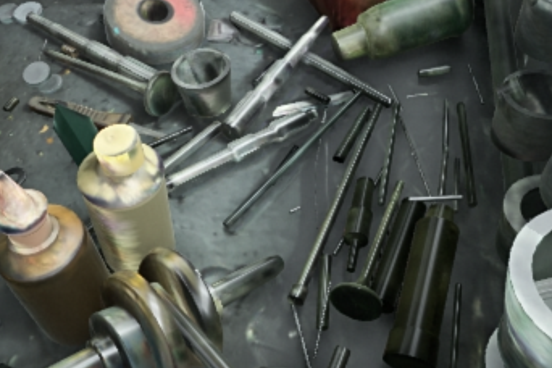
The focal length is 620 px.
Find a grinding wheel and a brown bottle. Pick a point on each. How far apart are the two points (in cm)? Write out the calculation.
Grinding wheel: at (146, 18), depth ≈ 63.0 cm
Brown bottle: at (73, 275), depth ≈ 36.9 cm
Difference in the image plane ≈ 23.5 cm
Depth difference = 63.0 − 36.9 = 26.1 cm
Distance = √(difference in the image plane² + depth difference²) = √(23.5² + 26.1²) = 35.1 cm
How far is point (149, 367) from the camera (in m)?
0.365
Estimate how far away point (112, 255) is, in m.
0.439
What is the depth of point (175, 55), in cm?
60.0
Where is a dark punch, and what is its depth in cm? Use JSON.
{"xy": [249, 204], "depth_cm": 49.0}
